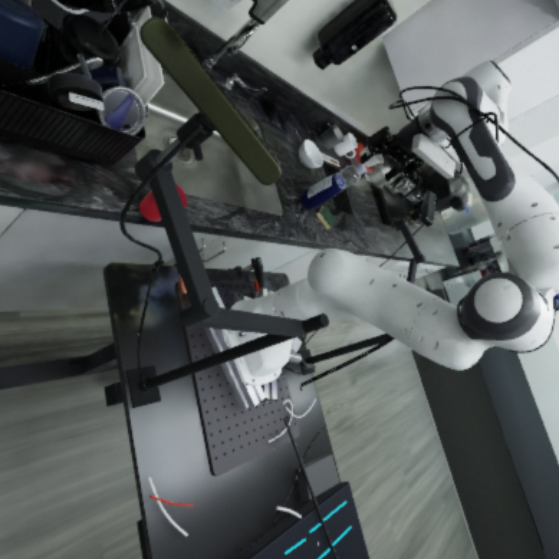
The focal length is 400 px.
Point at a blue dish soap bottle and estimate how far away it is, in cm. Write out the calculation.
Pixel: (309, 203)
Edges: (301, 204), (356, 170)
Size in the image = √((356 - 301)² + (204 - 170)²) = 65 px
True size ≈ 24.0 cm
Depth = focal length · true size / size in the image = 400 · 24.0 / 65 = 147.7 cm
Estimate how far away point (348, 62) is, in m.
1.501
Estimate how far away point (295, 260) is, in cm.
165.3
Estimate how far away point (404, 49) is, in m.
1.378
